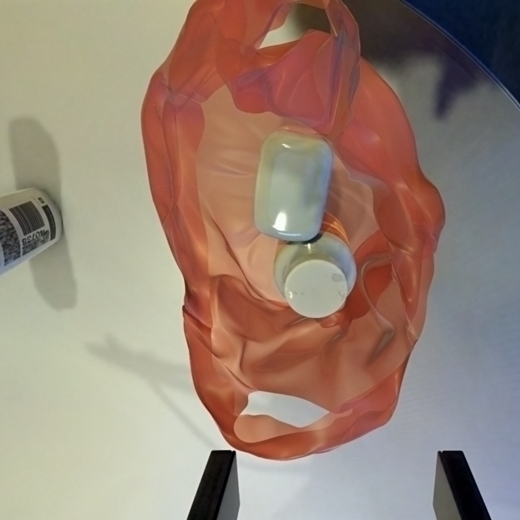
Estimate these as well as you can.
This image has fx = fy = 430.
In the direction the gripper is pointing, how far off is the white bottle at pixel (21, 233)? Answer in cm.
17.3
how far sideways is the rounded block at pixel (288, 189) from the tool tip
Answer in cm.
2.3 left
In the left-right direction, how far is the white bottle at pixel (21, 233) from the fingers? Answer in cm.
20.7 left
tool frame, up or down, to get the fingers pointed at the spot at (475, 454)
down
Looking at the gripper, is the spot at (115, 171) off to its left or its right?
left
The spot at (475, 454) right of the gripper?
Yep
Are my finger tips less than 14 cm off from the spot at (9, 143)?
Nope
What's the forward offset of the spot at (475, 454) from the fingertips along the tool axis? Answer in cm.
25.5
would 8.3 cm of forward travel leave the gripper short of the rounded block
Yep
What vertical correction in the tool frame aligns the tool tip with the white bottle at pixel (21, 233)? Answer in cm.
3.0 up
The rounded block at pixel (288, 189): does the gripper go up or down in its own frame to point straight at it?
up
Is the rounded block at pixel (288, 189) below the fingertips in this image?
Nope
